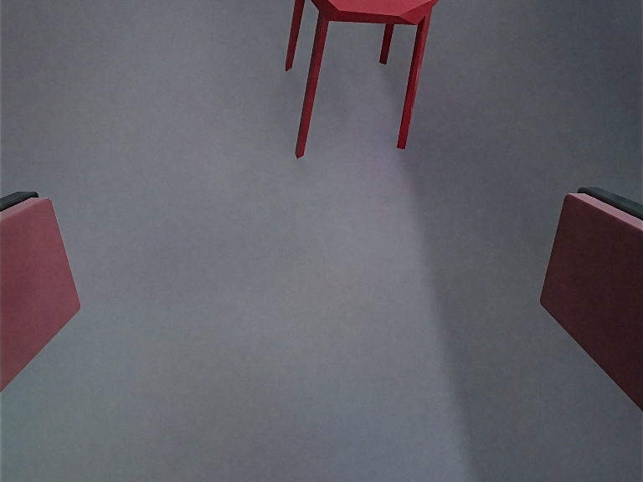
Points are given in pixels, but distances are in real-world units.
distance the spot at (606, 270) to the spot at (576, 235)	0.9 cm
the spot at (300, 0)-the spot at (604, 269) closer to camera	the spot at (604, 269)
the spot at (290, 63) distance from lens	113.0 cm
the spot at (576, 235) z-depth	7.0 cm
